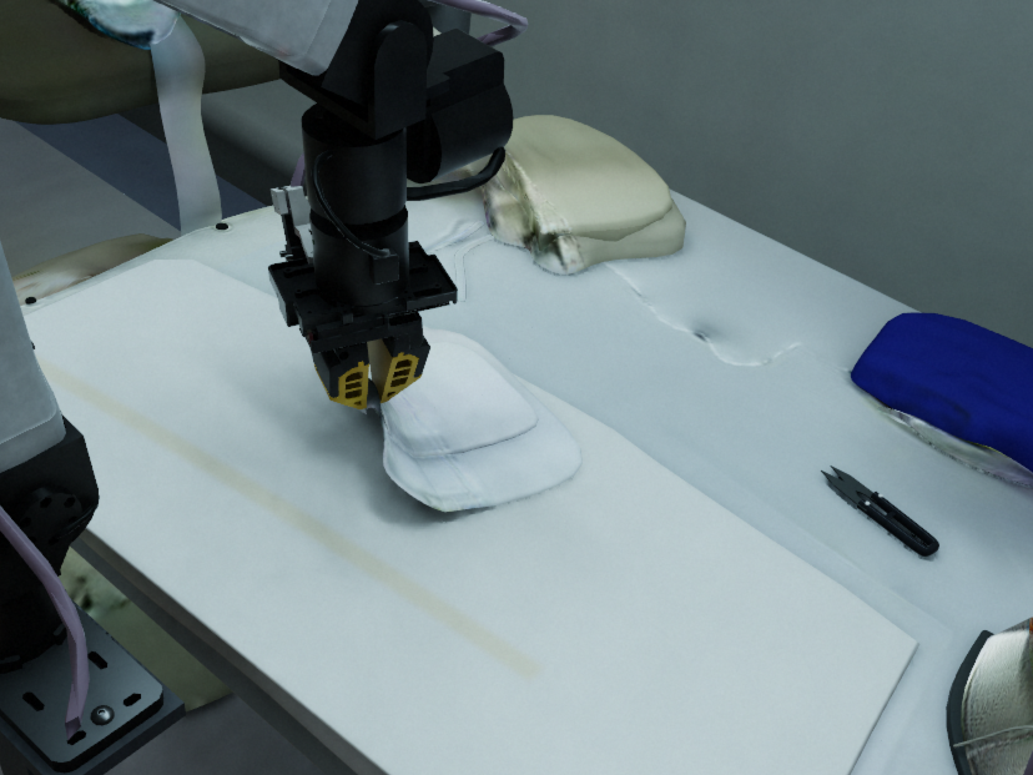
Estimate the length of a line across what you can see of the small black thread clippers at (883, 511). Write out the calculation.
Physical span ≈ 8.8 cm
Opposite edges: (841, 479), (935, 551)
Span in the image = √((935 − 841)² + (551 − 479)²) = 118 px
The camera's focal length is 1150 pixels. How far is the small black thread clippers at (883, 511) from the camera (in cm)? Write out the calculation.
Depth = focal length × physical span / span in the image = 1150 × 8.8 / 118 = 85.8 cm
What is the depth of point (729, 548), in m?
0.785
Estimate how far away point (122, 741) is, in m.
0.619
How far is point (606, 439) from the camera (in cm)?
85.2
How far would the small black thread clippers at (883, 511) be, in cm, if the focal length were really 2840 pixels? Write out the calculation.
Depth = focal length × physical span / span in the image = 2840 × 8.8 / 118 = 211.8 cm
